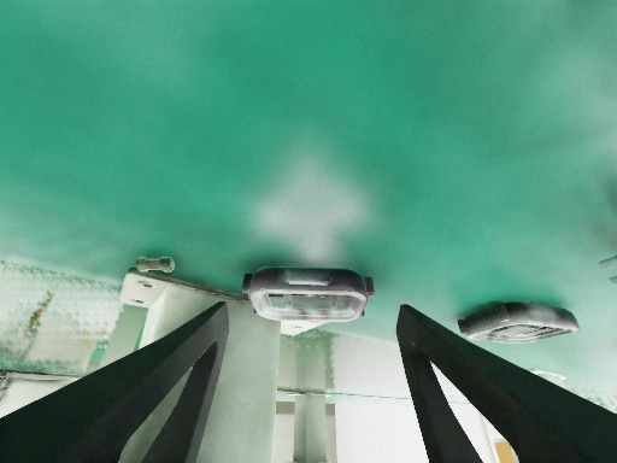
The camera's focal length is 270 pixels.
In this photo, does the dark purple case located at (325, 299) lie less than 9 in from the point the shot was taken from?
yes
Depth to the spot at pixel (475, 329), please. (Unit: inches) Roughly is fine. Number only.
6
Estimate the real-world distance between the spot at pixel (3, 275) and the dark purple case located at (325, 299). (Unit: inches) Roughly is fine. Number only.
6
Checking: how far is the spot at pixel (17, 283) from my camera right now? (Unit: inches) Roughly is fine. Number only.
5
